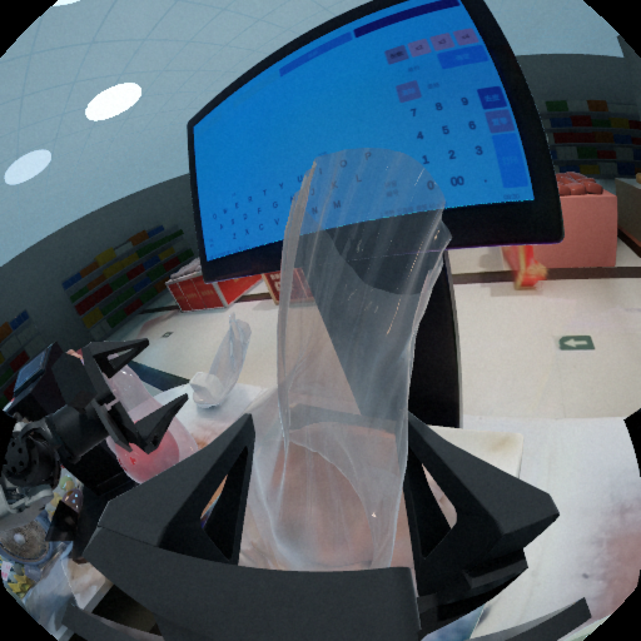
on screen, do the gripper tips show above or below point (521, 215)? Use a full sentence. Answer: The gripper tips appear below point (521, 215) in the photo.
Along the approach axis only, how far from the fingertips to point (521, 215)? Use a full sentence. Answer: The axial distance from the jaws to point (521, 215) is 66 mm.
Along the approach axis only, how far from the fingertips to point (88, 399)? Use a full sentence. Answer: The axial distance from the jaws to point (88, 399) is 49 mm.
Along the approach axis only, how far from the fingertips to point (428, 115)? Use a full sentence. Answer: The axial distance from the jaws to point (428, 115) is 109 mm.
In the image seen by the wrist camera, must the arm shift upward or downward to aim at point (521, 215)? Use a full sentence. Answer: To aim directly at point (521, 215), the end effector must shift, in its own camera frame, up.
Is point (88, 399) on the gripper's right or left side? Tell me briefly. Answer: Point (88, 399) lies to the gripper's left.
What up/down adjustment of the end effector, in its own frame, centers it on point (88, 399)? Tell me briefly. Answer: The gripper should go 49 mm down.
